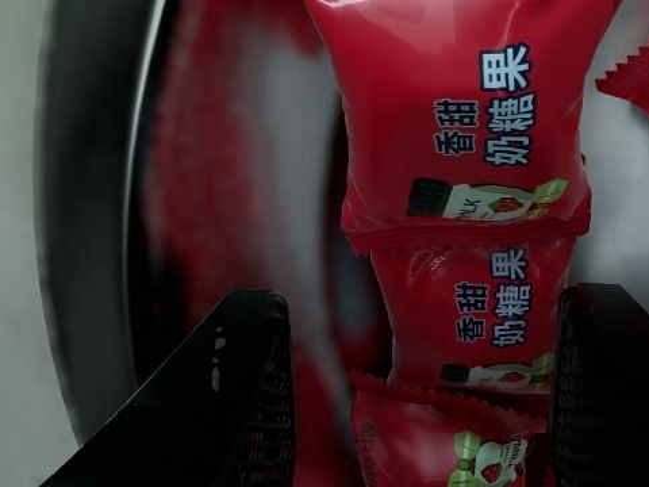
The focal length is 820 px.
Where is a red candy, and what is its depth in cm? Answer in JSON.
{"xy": [400, 448], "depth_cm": 11.7}
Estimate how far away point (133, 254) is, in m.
0.076
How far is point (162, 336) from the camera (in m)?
0.085
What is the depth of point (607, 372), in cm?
7.0
